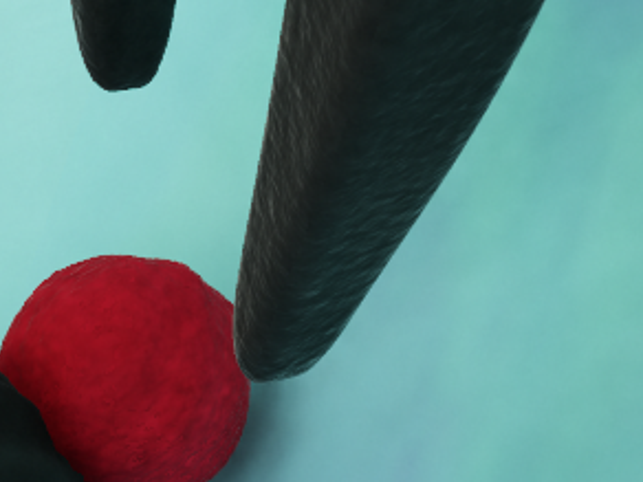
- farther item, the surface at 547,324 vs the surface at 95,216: the surface at 95,216
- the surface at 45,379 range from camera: 258 mm
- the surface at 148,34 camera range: 248 mm
